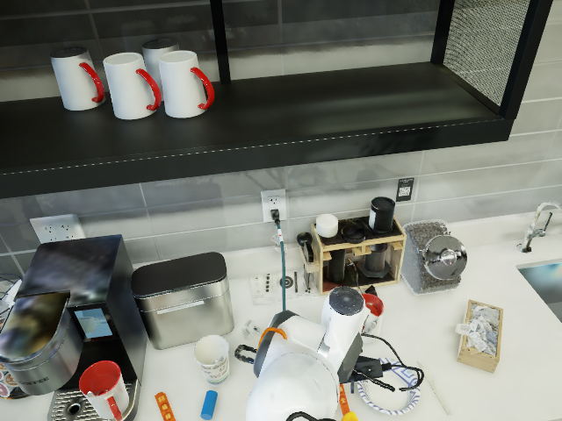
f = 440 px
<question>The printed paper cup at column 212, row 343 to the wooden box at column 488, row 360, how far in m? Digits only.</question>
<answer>0.700</answer>
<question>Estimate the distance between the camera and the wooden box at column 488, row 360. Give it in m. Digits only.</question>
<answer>1.100</answer>
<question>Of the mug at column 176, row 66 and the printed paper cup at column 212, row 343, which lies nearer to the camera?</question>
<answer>mug</answer>
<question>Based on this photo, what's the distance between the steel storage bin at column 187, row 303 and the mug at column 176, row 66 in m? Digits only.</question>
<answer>0.604</answer>
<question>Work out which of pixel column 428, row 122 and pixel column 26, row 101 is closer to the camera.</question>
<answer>pixel column 428, row 122</answer>
